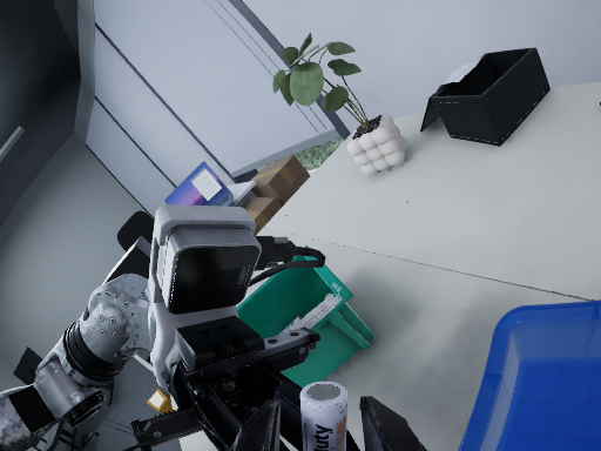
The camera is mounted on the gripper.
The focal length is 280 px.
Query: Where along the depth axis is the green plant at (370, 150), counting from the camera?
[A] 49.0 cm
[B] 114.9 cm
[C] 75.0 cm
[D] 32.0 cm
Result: [A] 49.0 cm
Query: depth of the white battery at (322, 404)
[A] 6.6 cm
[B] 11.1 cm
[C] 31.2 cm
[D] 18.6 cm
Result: [A] 6.6 cm
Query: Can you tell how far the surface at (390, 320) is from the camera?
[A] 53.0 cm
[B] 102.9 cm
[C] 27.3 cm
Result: [C] 27.3 cm
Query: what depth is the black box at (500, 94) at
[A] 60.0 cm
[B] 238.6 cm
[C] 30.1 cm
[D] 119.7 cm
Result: [C] 30.1 cm
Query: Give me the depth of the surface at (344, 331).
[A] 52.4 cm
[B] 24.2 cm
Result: [B] 24.2 cm
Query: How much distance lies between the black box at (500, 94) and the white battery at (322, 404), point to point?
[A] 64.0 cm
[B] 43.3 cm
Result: [B] 43.3 cm
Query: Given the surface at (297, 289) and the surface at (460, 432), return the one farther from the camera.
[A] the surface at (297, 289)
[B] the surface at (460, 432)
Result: [A] the surface at (297, 289)
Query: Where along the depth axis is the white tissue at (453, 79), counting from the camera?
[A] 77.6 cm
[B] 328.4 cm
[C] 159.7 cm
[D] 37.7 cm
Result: [D] 37.7 cm
